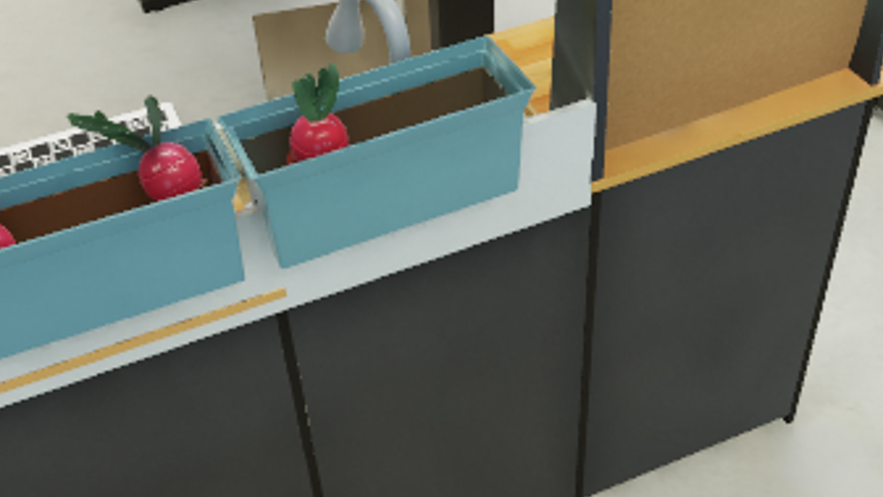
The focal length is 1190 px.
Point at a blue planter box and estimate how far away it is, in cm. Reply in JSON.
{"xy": [442, 127], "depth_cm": 100.2}
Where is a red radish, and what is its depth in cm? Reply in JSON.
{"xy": [166, 164], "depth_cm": 96.6}
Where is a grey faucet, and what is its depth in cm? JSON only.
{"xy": [345, 22], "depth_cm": 112.3}
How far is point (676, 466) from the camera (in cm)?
161.8
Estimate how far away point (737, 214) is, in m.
1.308
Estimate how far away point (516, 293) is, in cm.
124.2
